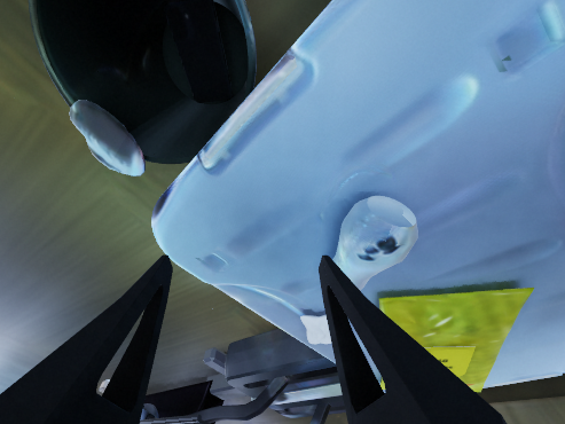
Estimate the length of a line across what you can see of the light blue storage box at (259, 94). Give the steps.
Actual span ≈ 10.6 cm
Edges: (204, 155), (294, 57)
Span in pixels = sqrt((294 - 204)^2 + (155 - 57)^2) = 133 px
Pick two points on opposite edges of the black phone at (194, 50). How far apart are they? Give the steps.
Actual span ≈ 8.8 cm
Edges: (179, 54), (223, 45)
Span in pixels = sqrt((223 - 179)^2 + (54 - 45)^2) = 45 px
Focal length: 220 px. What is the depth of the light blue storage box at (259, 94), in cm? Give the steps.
Depth = focal length * actual span / span in pixels = 220 * 10.6 / 133 = 17.5 cm
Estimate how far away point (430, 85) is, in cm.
15.5
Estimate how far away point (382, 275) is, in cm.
25.7
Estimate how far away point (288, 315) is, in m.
0.325
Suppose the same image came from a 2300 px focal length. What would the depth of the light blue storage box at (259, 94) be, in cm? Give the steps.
Depth = focal length * actual span / span in pixels = 2300 * 10.6 / 133 = 183.3 cm
